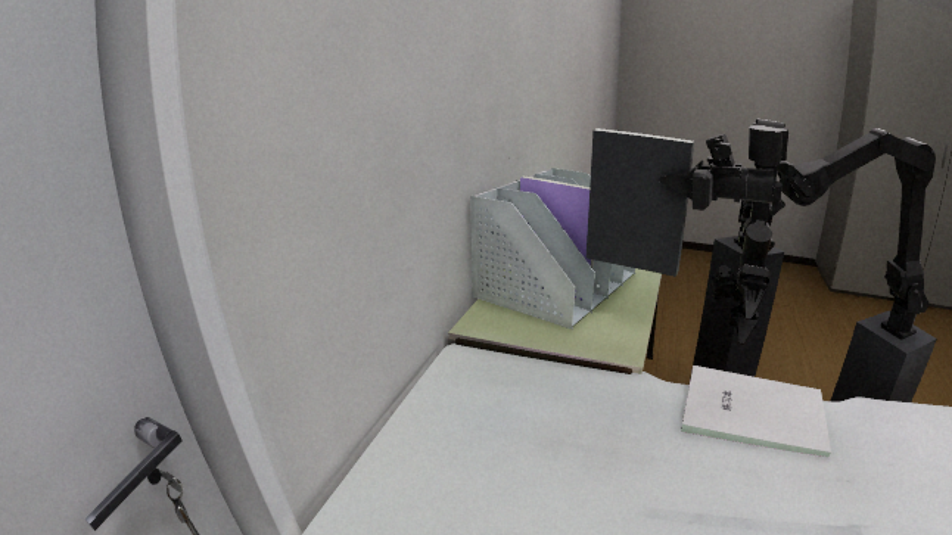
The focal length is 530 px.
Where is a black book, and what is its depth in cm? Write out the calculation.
Location: (619, 183)
Edge pixels: (589, 197), (686, 208)
Size in the image = √((686 − 589)² + (208 − 197)²) = 98 px
Physical size ≈ 18.5 cm
Depth = focal length × physical size / size in the image = 530 × 18.5 / 98 = 100.1 cm
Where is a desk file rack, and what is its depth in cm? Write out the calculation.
Location: (509, 207)
Edge pixels: (470, 218), (592, 312)
Size in the image = √((592 − 470)² + (312 − 218)²) = 154 px
Physical size ≈ 33.0 cm
Depth = focal length × physical size / size in the image = 530 × 33.0 / 154 = 113.6 cm
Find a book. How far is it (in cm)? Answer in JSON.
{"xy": [722, 414], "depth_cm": 83.4}
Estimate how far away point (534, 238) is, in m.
1.04
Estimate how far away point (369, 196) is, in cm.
72.9
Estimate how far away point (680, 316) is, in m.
2.65
